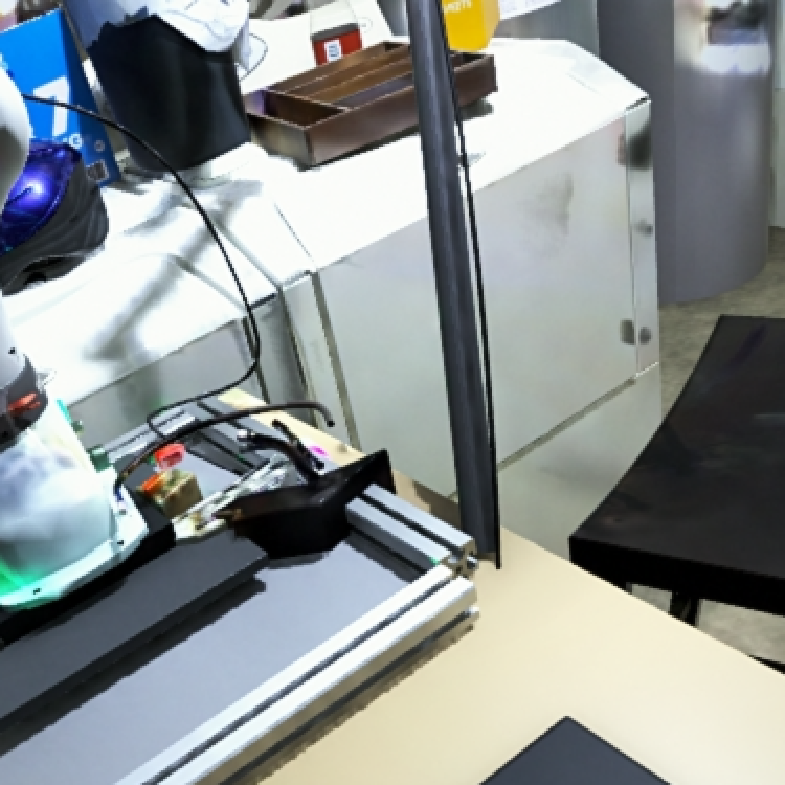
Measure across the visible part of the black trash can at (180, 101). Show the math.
True size: about 20.1 cm
Edges: (145, 17), (206, 162)
Apparent size = sqrt((206 - 145)^2 + (162 - 17)^2) = 157 px
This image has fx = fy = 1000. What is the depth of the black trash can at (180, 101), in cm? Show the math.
Distance from the camera = focal length * true size / apparent size = 1000 * 20.1 / 157 = 128.0 cm
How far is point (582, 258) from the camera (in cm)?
152.8
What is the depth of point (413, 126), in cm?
142.1
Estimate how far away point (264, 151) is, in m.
1.42
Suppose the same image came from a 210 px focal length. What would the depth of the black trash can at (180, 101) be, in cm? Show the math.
Distance from the camera = focal length * true size / apparent size = 210 * 20.1 / 157 = 26.9 cm
